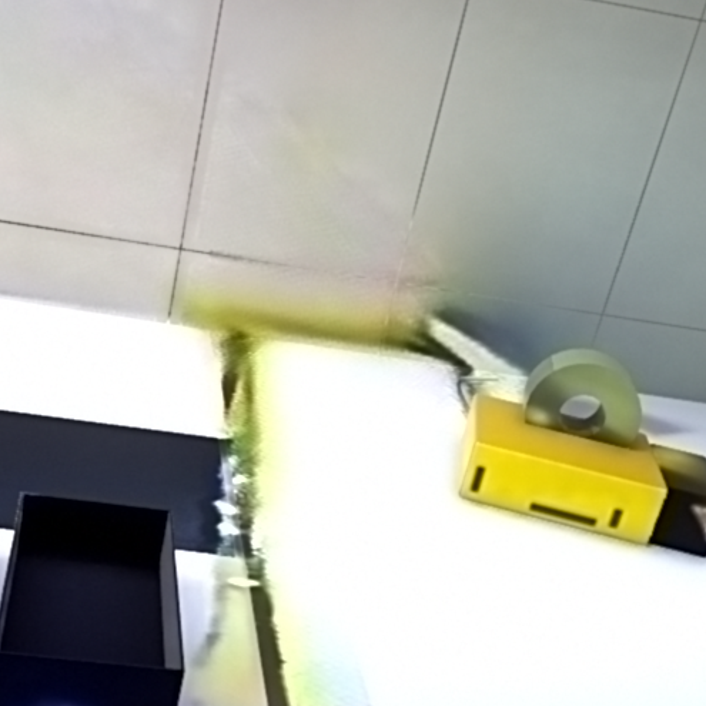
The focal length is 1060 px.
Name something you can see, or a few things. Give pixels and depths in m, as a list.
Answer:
- yellow tape dispenser (681,501): 0.937 m
- black box (69,598): 0.665 m

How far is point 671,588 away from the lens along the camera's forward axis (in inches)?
34.89

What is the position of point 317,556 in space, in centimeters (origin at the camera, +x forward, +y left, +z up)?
(79.7, 2.7, -15.4)

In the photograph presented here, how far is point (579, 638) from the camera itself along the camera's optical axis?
779 mm

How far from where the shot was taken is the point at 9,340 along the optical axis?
3.487ft

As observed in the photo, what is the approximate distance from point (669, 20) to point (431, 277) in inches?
14.24

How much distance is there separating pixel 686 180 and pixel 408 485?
547mm

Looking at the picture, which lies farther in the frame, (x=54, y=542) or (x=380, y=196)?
(x=380, y=196)

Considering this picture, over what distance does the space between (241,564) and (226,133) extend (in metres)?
0.557

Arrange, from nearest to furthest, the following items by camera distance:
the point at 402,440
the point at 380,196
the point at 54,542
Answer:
the point at 54,542
the point at 402,440
the point at 380,196

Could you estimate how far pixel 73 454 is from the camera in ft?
2.813

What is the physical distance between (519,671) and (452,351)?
612 mm

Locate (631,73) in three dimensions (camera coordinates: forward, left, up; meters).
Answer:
(1.214, -0.294, 0.299)

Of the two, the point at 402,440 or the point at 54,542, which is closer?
the point at 54,542

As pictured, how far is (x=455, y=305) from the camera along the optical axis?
127.4 centimetres

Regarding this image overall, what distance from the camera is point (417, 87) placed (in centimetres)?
117.6

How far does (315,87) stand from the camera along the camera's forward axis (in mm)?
1155

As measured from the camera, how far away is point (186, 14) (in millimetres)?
1104
